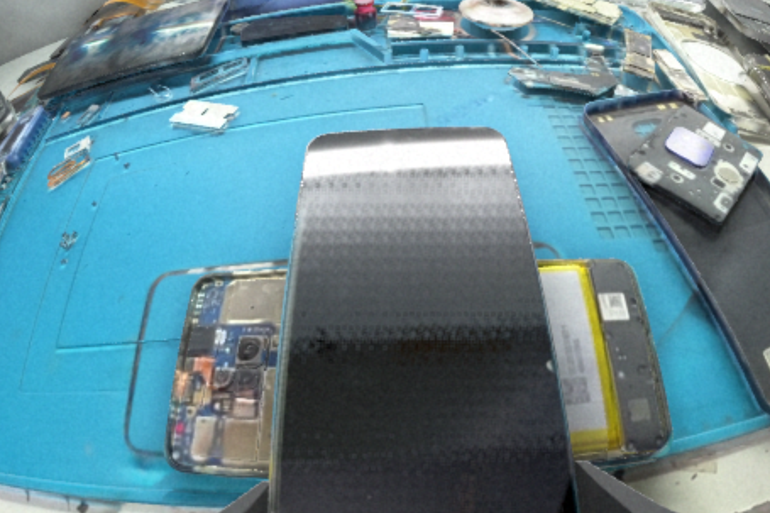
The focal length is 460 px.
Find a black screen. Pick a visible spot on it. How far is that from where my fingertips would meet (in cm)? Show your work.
Where the fingertips would meet: pixel (423, 495), depth ≈ 10.9 cm
Black screen: pixel (435, 501), depth ≈ 10.1 cm
Ahead = object depth − fingertip depth = 10.1 − 10.9 = -0.8 cm
Right of the fingertips ≈ 0.3 cm
Down from the fingertips ≈ -0.2 cm
Distance = √(ahead² + right² + down²) = √((-0.8)² + 0.3² + (-0.2)²) = 0.9 cm
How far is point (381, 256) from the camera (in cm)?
13.7
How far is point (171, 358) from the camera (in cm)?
15.7
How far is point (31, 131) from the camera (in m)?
0.224
